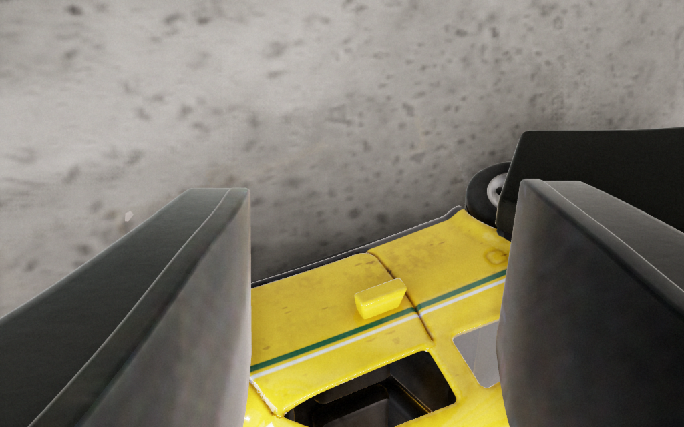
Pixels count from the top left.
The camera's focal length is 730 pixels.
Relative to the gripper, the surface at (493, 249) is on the right.
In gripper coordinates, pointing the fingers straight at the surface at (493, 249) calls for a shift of 0.7in right and 0.5in down.
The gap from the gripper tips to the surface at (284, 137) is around 2.0in.
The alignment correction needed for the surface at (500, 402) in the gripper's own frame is 0.6in right and 1.0in down.
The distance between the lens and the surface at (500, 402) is 3.6in.
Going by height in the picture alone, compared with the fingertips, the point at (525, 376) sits lower.
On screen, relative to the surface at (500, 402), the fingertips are higher.
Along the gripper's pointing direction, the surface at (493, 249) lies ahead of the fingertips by 1.0in.
